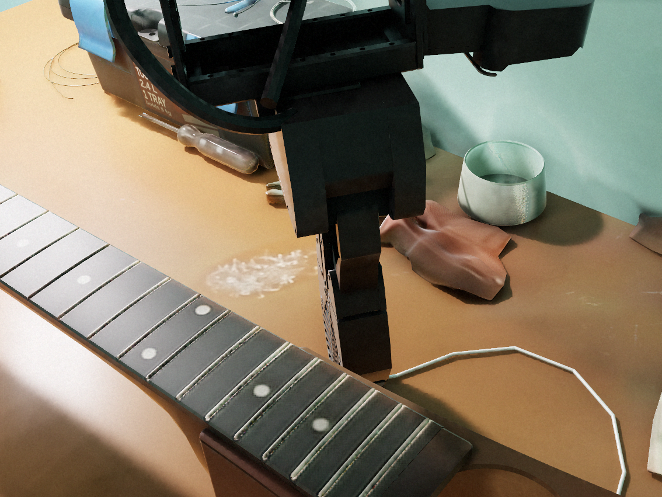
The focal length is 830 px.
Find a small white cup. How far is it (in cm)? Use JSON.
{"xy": [517, 198], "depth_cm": 55.1}
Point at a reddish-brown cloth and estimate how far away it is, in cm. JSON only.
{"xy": [432, 237], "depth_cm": 54.2}
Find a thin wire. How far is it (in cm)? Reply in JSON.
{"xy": [571, 369], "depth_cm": 46.0}
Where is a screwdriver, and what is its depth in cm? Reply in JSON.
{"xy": [208, 141], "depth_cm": 63.2}
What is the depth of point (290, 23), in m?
0.327
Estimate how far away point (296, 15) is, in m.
0.329
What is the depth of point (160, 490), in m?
0.413
